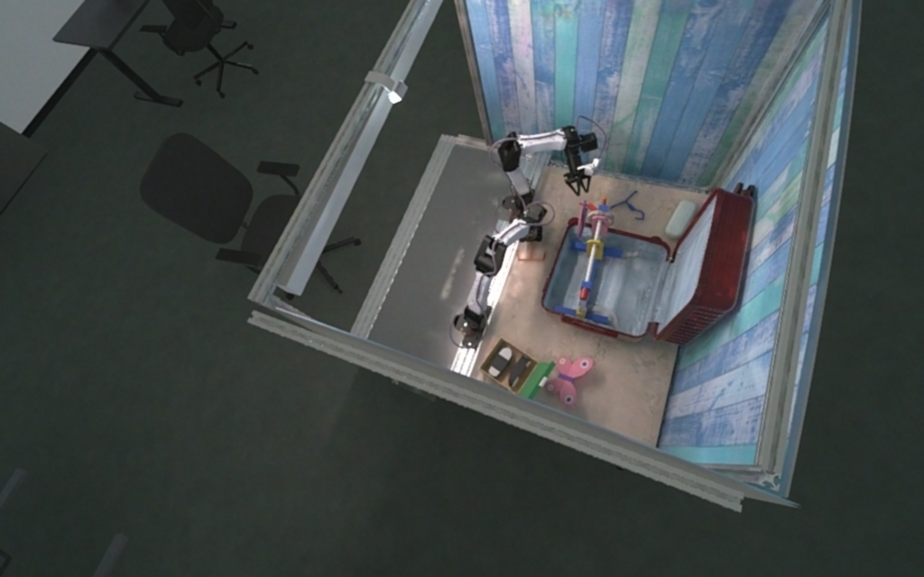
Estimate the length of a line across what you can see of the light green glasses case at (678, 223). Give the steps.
Actual span ≈ 17.9 cm
Opposite edges: (671, 237), (691, 201)
Span in pixels = sqrt((691 - 671)^2 + (237 - 201)^2) = 41 px
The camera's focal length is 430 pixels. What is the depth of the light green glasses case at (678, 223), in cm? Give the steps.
Distance from the camera = focal length * actual span / span in pixels = 430 * 17.9 / 41 = 187.7 cm
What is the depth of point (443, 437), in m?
2.44
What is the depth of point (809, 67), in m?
1.17
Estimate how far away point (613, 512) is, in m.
2.15
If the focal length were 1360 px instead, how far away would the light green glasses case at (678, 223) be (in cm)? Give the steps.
Distance from the camera = focal length * actual span / span in pixels = 1360 * 17.9 / 41 = 593.8 cm
